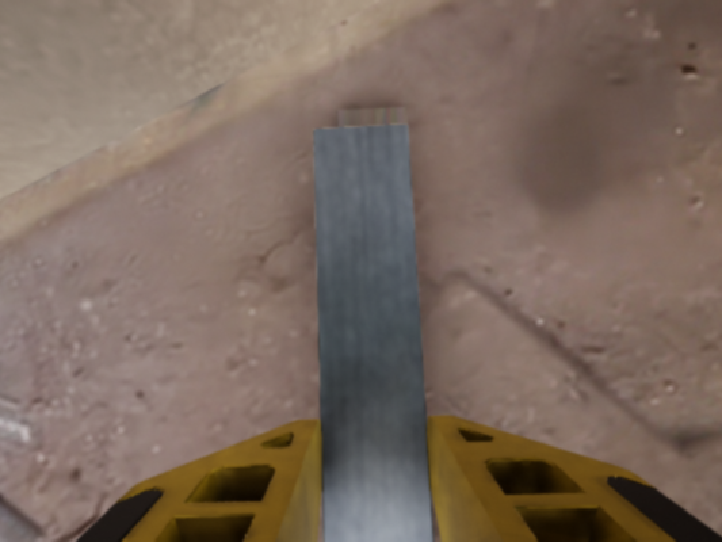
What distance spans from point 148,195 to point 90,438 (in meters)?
0.08

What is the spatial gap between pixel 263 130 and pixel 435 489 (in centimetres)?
12.1

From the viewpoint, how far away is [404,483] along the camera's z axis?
0.292ft

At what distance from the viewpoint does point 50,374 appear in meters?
0.13

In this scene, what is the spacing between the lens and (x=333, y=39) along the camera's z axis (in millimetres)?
146

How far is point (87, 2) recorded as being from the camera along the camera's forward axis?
0.09 meters

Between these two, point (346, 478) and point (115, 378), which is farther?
point (115, 378)

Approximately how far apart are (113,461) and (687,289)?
0.646 ft

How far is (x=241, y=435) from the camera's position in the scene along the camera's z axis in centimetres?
13.0

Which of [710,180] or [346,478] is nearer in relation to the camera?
[346,478]

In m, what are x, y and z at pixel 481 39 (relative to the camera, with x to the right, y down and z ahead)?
(0.043, -0.083, 0.148)

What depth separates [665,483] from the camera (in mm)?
133

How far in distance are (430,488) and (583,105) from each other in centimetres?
13.6

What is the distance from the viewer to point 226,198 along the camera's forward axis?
139 millimetres

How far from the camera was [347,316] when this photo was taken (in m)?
0.10

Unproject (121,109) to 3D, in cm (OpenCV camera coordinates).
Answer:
(-7.7, -5.2, 12.9)

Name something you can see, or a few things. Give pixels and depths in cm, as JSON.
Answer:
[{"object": "grey metal strip", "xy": [382, 445], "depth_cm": 9.0}]

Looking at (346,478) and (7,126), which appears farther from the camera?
(7,126)
